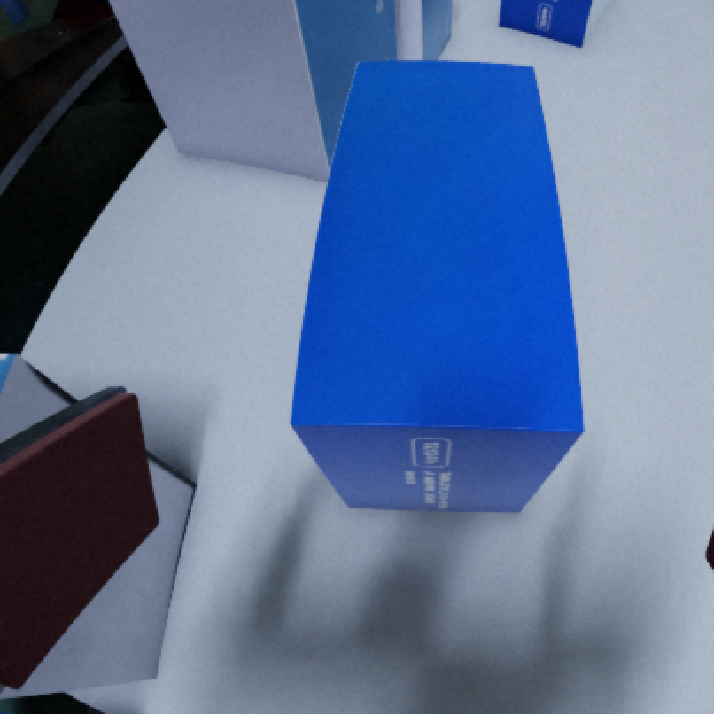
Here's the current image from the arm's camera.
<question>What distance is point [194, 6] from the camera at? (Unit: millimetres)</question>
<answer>219mm, roughly.</answer>
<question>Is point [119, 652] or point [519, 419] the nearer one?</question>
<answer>point [519, 419]</answer>
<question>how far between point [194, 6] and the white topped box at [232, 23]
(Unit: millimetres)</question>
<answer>Roughly 25mm.</answer>
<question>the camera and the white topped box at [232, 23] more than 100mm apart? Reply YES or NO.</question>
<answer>YES</answer>
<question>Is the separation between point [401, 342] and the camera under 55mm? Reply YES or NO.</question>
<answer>NO</answer>
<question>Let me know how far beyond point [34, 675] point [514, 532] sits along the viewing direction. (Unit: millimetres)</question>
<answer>It's 80mm farther away.</answer>
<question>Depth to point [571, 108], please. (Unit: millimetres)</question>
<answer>321mm.</answer>
